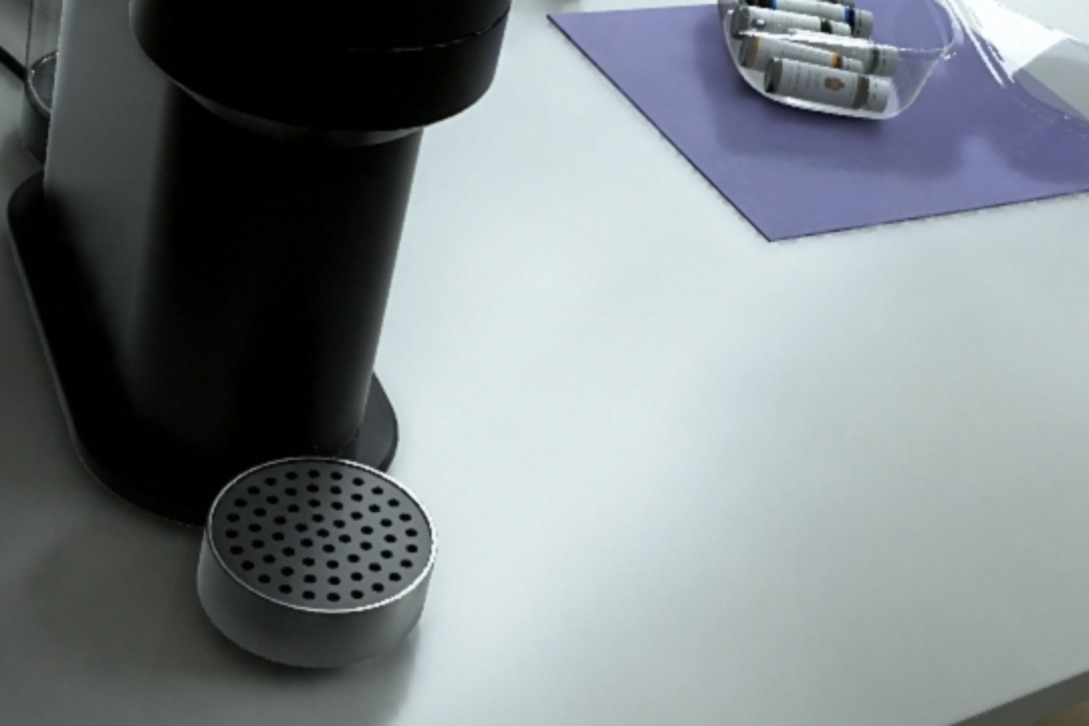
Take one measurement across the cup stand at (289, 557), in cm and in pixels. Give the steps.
True span ≈ 8.5 cm
Edges: (203, 542), (429, 581)
Span in pixels = sqrt((429 - 203)^2 + (581 - 542)^2) = 229 px
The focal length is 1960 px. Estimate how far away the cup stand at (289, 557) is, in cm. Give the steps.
Depth = focal length * true span / span in pixels = 1960 * 8.5 / 229 = 72.8 cm
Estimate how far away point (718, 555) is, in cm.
85.3
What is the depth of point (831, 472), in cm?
92.5
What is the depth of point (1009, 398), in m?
1.019
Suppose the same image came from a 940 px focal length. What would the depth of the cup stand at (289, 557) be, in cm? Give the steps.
Depth = focal length * true span / span in pixels = 940 * 8.5 / 229 = 34.9 cm
